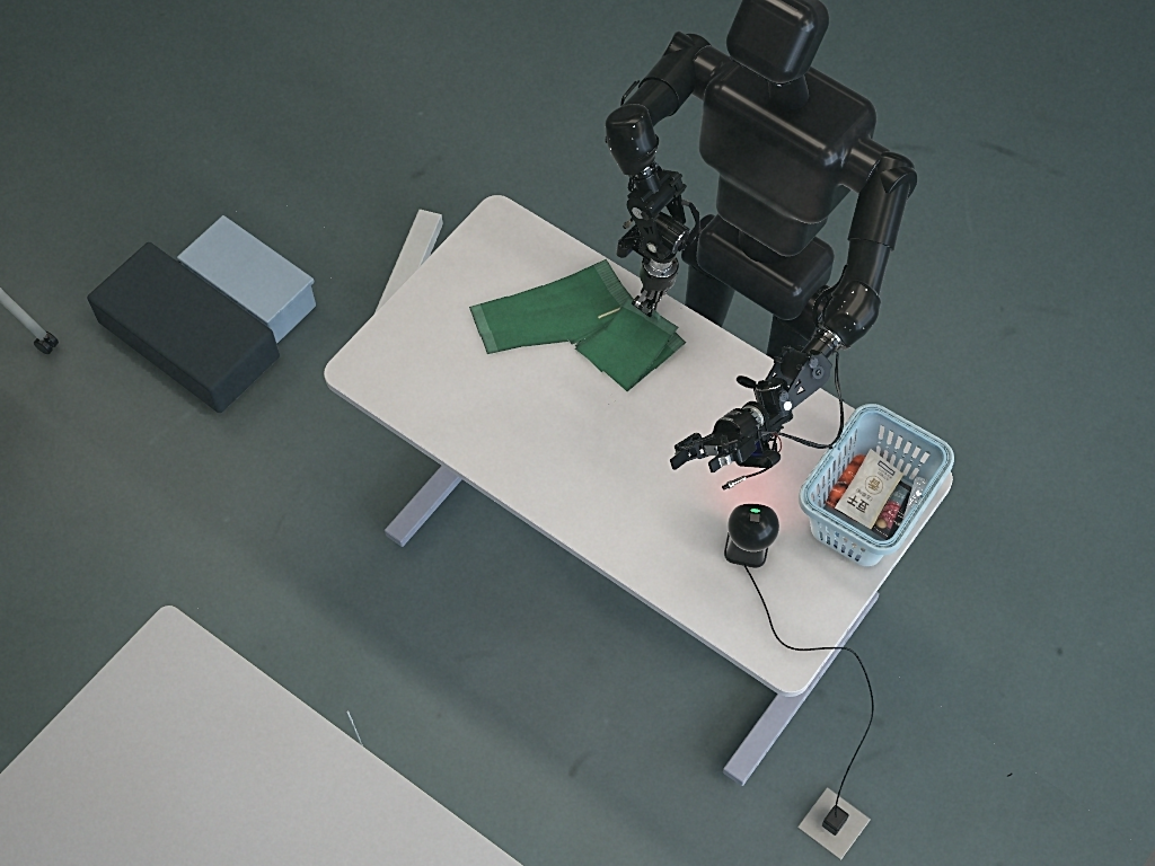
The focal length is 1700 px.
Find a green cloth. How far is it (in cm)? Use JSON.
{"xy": [572, 318], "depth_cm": 361.5}
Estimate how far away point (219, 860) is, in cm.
306.3
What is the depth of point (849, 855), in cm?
381.4
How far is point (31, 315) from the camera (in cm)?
453.2
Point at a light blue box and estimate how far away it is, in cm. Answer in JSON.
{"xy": [248, 259], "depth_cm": 445.4}
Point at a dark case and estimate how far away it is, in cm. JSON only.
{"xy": [140, 315], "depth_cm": 437.4}
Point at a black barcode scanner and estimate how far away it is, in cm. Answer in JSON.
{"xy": [751, 522], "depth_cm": 322.6}
